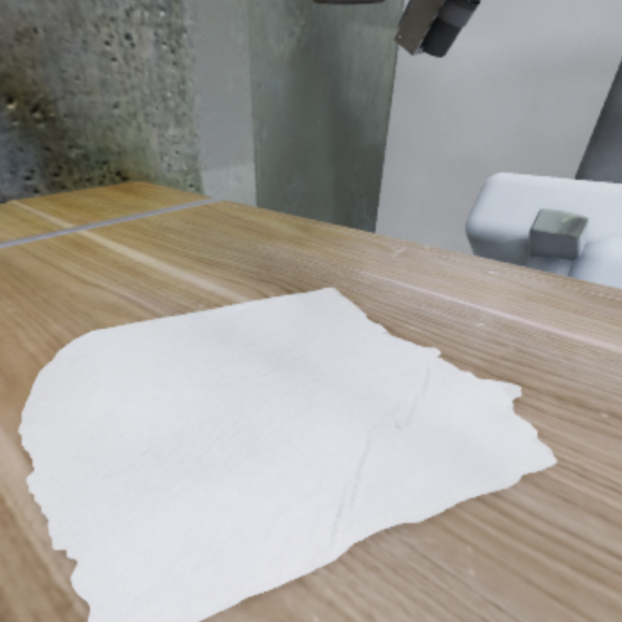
Pixel x=160, y=595 is how far from the camera? I need it in inches.
3.9
Pixel x=597, y=408 vs pixel x=88, y=328, which is nearer the lens?
pixel x=597, y=408
Is the white paper at x=202, y=511 more distant from the camera than 2.2 inches?
Yes
